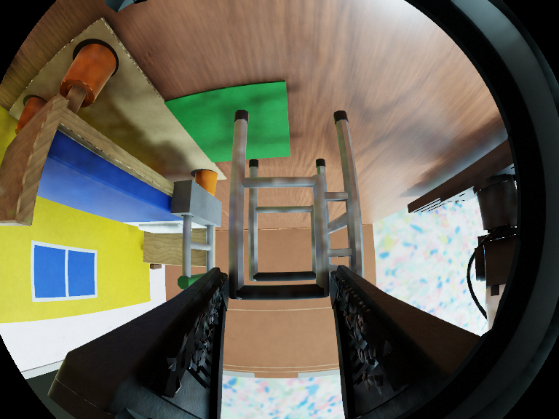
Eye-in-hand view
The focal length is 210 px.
The hand rail seen at (187, 243) is at a depth of 16.1 centimetres.
The bed seen at (105, 183) is at a depth of 9.1 centimetres.
The orange tapered cylinder seen at (94, 67) is at a depth of 6.2 centimetres.
The surface at (140, 252) is at a depth of 29.2 centimetres.
The surface at (299, 274) is at a depth of 15.8 centimetres.
The surface at (262, 310) is at a depth of 70.3 centimetres.
